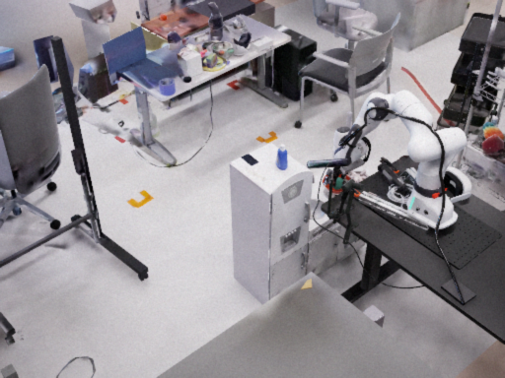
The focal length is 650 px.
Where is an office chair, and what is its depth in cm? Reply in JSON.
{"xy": [26, 142], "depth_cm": 329.8}
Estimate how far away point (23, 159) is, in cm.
333.8
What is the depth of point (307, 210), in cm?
311.6
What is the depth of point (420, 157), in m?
2.57
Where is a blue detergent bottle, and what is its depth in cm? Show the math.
Position in the image: (281, 157)
Endpoints: (281, 150), (281, 170)
Size in the image = 170 - 150 = 20 px
Physical size ~ 9.6 cm
Distance = focal length * physical size / size in the image = 650 * 9.6 / 20 = 312.0 cm
